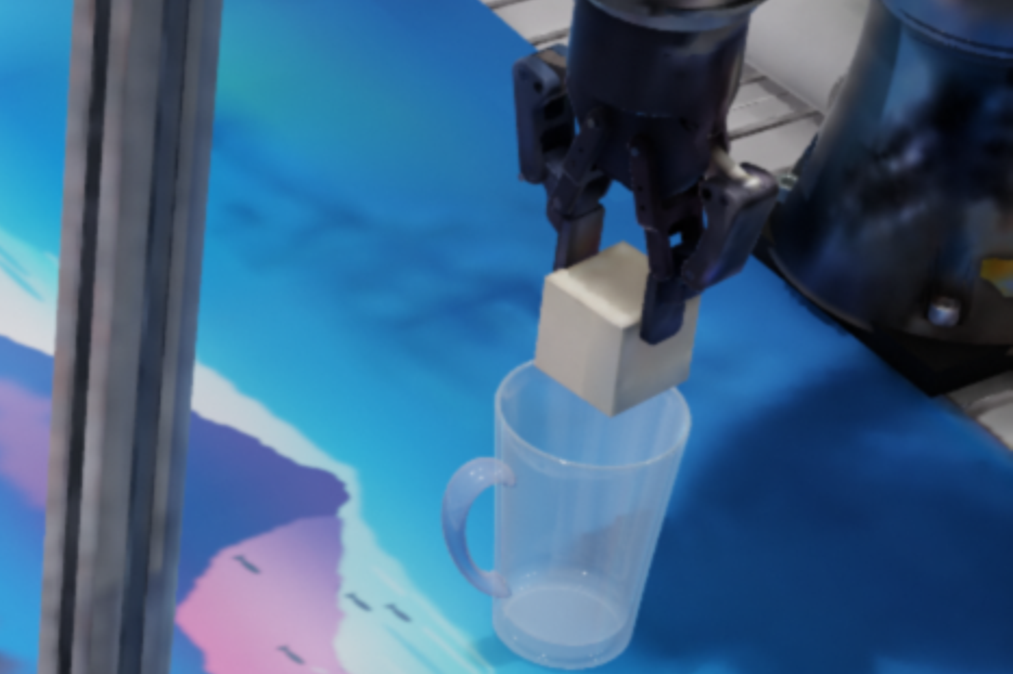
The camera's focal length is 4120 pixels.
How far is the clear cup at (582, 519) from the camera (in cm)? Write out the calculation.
Physical size ~ 10.4 cm
Opposite edges: (449, 481), (656, 540)
Size in pixels = sqrt((656 - 449)**2 + (540 - 481)**2) = 215 px
Depth = focal length * physical size / size in pixels = 4120 * 10.4 / 215 = 199.3 cm
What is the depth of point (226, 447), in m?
2.065
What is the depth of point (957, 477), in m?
2.099
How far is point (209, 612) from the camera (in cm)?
195.9
